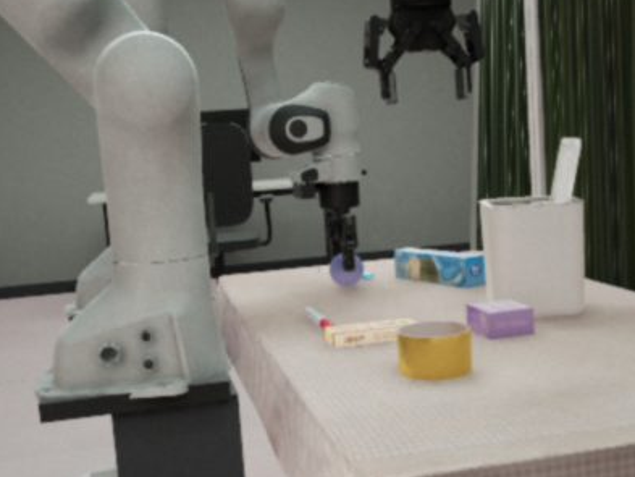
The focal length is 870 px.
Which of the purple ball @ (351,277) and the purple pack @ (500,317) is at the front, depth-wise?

purple pack

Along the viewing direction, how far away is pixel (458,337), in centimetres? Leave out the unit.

97.3

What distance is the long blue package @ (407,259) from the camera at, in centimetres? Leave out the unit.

164.7

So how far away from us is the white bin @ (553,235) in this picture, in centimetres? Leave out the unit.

123.5

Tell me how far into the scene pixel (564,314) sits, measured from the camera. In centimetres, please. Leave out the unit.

125.4

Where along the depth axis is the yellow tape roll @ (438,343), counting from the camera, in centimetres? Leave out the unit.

96.7

